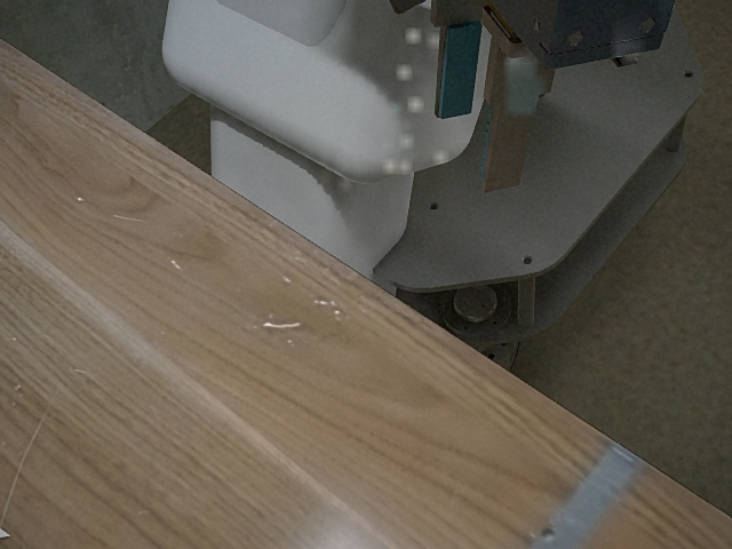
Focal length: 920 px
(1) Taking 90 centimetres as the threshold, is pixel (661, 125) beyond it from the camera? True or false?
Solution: true
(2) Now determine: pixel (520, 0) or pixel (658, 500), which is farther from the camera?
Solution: pixel (658, 500)
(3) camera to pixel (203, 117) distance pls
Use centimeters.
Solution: 186.7 centimetres
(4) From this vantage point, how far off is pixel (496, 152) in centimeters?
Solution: 38.3 centimetres
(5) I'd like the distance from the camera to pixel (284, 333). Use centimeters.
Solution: 52.1 centimetres
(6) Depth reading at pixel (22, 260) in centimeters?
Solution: 57.6 centimetres
